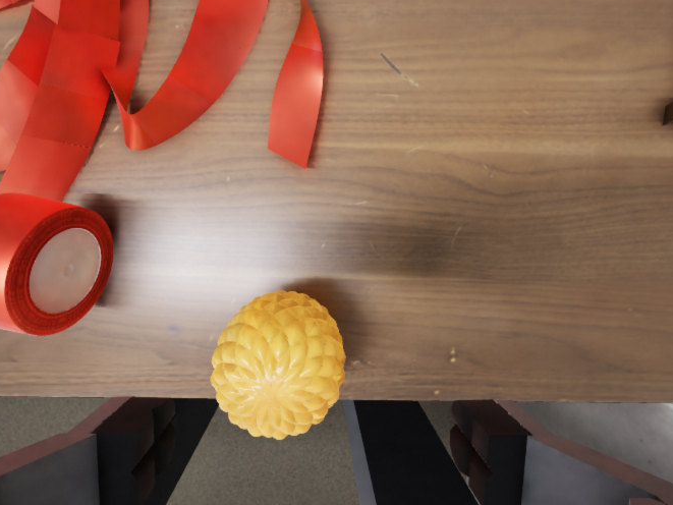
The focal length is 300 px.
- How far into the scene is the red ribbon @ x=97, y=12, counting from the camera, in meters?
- The camera is 0.195 m from the red ribbon @ x=97, y=12.
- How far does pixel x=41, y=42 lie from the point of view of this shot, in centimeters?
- The camera is 20.1 cm from pixel x=41, y=42.
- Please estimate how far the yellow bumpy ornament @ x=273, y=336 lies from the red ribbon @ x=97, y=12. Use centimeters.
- It comes to 23.8 cm.
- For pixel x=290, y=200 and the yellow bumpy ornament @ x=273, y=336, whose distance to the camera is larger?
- Pixel x=290, y=200, I'd say.
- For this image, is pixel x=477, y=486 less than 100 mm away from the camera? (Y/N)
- Y.
